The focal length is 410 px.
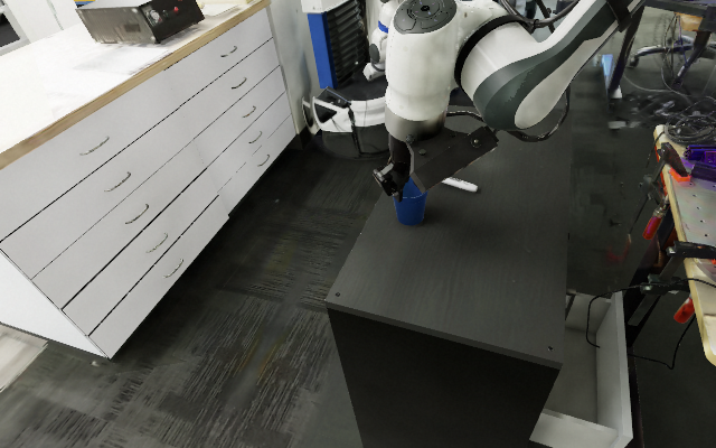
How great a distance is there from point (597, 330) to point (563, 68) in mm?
758

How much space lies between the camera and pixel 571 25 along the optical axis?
0.43m

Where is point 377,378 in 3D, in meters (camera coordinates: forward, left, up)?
(0.856, -0.041, -0.320)

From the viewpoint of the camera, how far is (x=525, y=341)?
630 millimetres

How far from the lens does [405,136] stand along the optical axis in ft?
1.89

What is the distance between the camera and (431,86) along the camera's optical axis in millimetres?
498

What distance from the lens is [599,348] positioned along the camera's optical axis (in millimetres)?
935

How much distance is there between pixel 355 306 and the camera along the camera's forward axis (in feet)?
2.34

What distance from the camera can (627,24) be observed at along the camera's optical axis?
17.32 inches

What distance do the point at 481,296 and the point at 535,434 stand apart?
13.54 inches

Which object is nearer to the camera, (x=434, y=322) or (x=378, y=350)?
(x=434, y=322)

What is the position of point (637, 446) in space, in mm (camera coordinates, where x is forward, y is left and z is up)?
(1112, -755, -601)

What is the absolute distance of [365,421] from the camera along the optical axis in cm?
105.1

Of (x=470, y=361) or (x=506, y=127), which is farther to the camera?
(x=470, y=361)

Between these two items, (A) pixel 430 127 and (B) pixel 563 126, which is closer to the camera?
(A) pixel 430 127

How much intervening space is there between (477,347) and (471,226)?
26.1 cm

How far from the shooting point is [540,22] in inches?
18.78

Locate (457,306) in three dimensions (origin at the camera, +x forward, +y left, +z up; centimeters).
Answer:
(69.0, -16.6, -13.8)

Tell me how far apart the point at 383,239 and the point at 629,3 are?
530 mm

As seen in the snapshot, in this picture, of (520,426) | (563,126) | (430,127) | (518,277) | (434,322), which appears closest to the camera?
(430,127)

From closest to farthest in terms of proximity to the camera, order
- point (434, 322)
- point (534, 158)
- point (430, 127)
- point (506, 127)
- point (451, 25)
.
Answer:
1. point (451, 25)
2. point (506, 127)
3. point (430, 127)
4. point (434, 322)
5. point (534, 158)

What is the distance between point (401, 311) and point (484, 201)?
33.6 cm

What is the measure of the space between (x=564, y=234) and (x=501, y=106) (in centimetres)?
42.0
